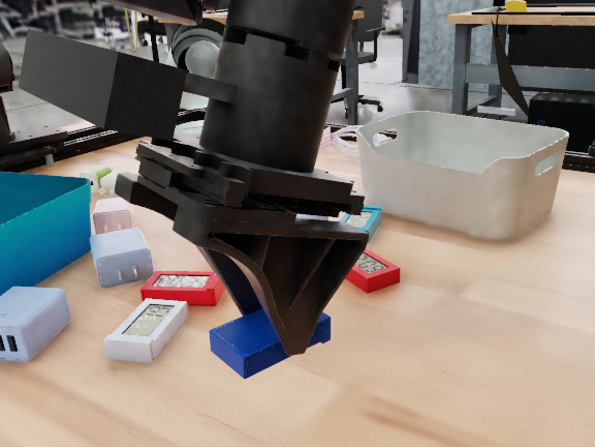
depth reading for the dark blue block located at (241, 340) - 32.5 centimeters
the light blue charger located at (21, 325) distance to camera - 41.6 centimeters
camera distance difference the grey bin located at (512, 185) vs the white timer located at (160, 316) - 8.6 centimeters
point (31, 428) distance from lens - 36.2 centimeters
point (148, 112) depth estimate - 20.7 centimeters
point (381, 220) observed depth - 62.6 centimeters
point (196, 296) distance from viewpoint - 47.9 centimeters
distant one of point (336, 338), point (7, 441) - point (336, 338)
